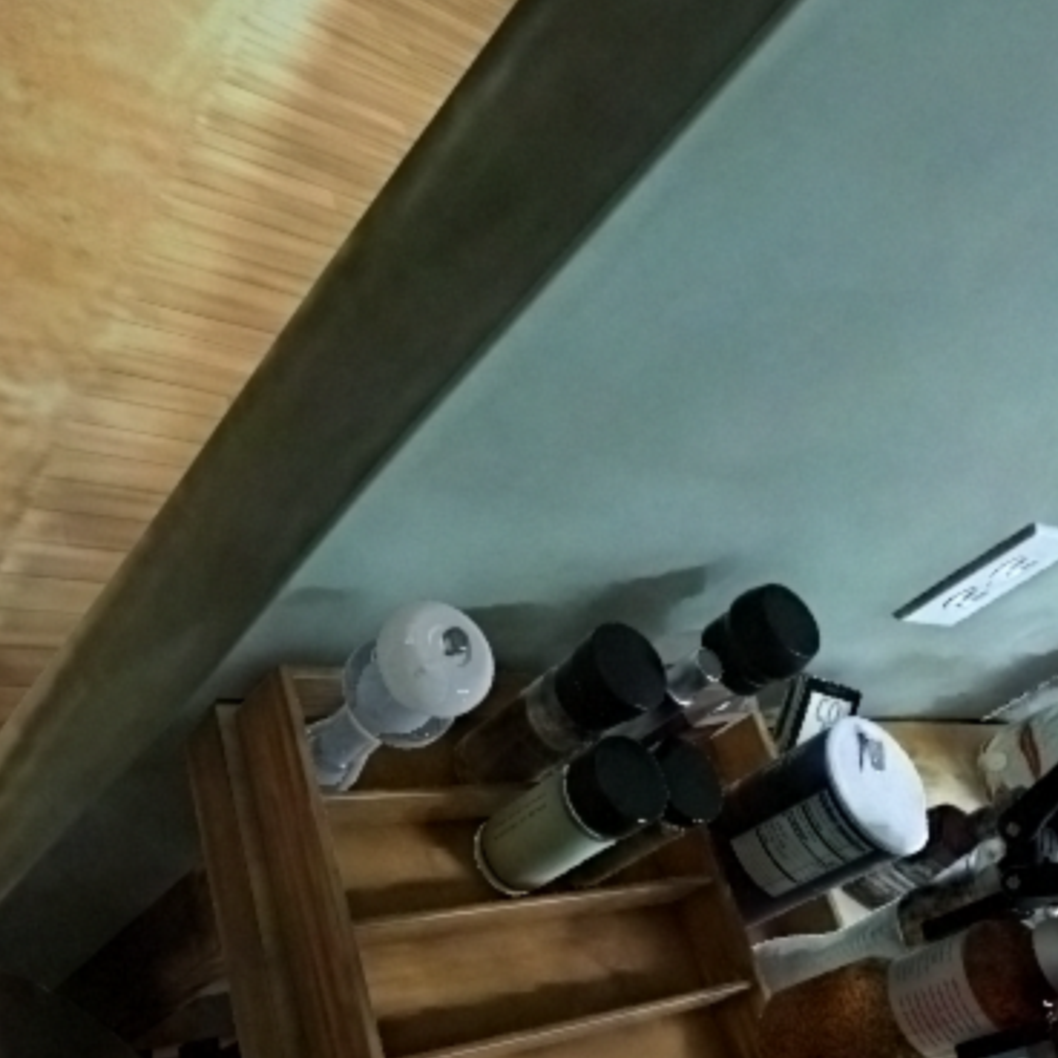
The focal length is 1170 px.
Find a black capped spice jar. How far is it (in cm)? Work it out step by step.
Pixel: (547, 843)
Endpoints: (514, 802), (561, 873)
Apparent span = √((561 − 514)² + (873 − 802)²) = 85 px
Actual span ≈ 4.5 cm
Depth = focal length × actual span / apparent span = 1170 × 4.5 / 85 = 61.9 cm
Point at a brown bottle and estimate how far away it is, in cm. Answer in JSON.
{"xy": [803, 1027], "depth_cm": 46.7}
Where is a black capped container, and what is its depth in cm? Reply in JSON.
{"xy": [536, 731], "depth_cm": 61.5}
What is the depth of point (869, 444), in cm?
57.0
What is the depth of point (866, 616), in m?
0.784
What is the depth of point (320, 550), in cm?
50.9
